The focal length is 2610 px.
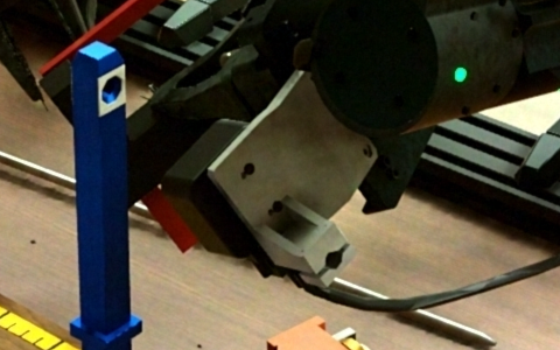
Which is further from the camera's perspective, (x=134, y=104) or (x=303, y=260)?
(x=134, y=104)

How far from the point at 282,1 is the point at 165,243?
0.332 meters

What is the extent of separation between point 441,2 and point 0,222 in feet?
1.599

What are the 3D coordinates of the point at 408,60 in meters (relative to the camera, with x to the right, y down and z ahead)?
(0.046, -0.041, 0.938)

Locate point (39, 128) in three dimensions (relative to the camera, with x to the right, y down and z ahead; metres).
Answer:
(-0.134, -0.026, 1.453)

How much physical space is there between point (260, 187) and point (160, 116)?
0.110 m

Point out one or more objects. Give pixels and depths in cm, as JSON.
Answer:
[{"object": "post", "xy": [99, 130], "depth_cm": 94.6}]

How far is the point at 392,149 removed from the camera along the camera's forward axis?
3.559ft

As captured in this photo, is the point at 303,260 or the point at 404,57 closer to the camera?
the point at 404,57

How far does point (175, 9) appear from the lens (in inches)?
60.66

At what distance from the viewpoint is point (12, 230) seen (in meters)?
1.365

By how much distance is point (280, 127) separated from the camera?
40.31 inches

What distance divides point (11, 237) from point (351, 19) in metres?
0.451

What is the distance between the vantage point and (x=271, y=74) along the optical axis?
1041 millimetres

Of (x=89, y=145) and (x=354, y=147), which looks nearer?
(x=89, y=145)

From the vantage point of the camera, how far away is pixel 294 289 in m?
1.321

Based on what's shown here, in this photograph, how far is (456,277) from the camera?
1333mm

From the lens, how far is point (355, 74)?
953 millimetres
